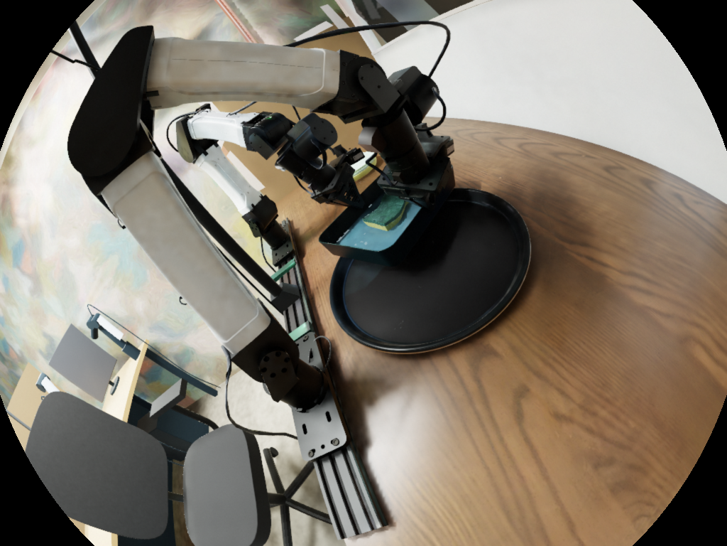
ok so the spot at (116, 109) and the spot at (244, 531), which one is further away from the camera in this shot spot at (244, 531)
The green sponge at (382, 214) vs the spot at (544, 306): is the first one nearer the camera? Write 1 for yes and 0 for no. 0
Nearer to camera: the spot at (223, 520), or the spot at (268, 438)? spot at (223, 520)
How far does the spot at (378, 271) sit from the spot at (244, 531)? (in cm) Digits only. 82.4
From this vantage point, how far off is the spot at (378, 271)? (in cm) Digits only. 48.1
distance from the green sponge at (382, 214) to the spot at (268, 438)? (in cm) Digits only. 136.9
